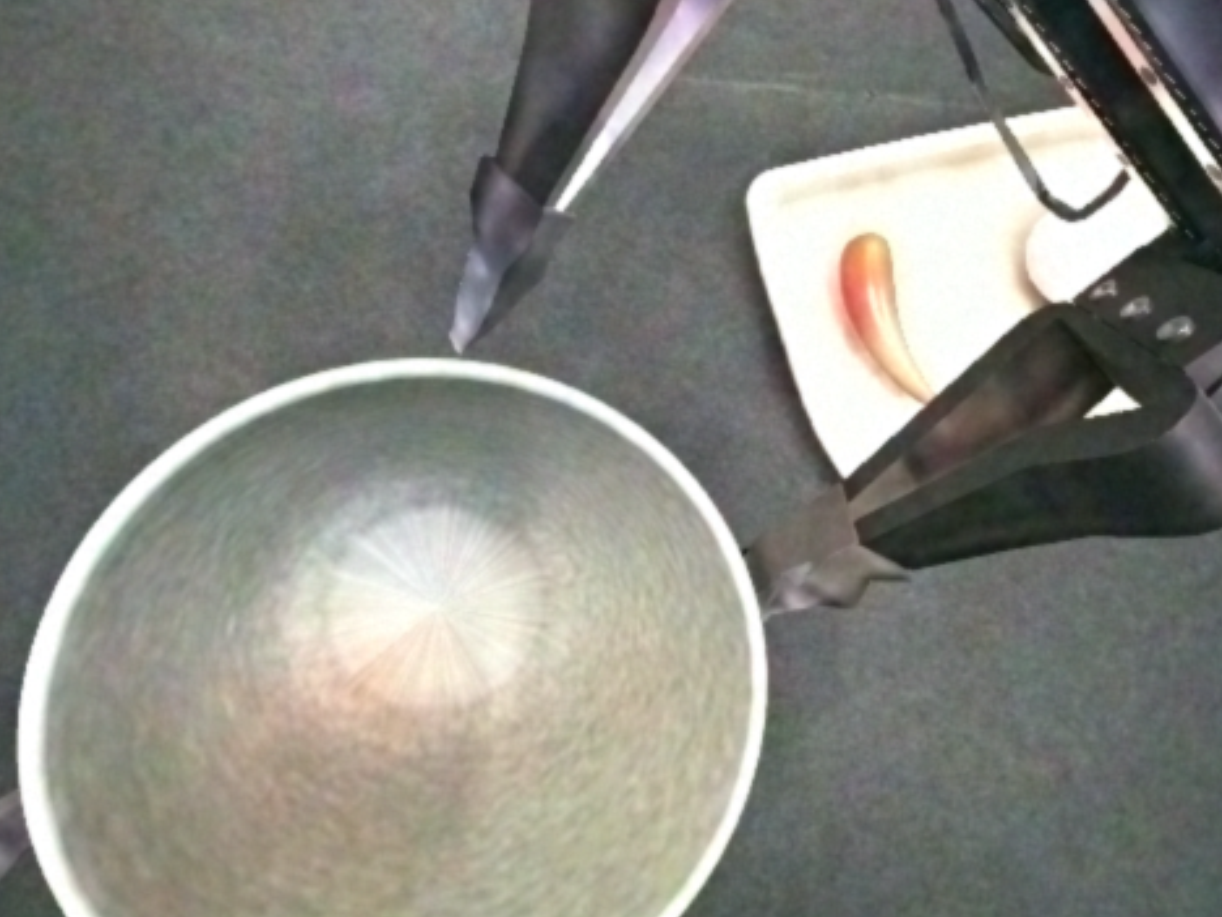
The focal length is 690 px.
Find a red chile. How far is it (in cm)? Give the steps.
Position in the image: (868, 314)
Edge pixels: (854, 237), (902, 389)
Size in pixels = sqrt((902 - 854)^2 + (389 - 237)^2) = 159 px
True size: about 6.2 cm
Distance from the camera = focal length * true size / size in pixels = 690 * 6.2 / 159 = 26.9 cm
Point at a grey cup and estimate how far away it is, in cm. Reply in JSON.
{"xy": [403, 643], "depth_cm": 18.9}
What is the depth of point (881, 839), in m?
0.25
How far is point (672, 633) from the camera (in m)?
0.15
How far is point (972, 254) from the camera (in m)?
0.29
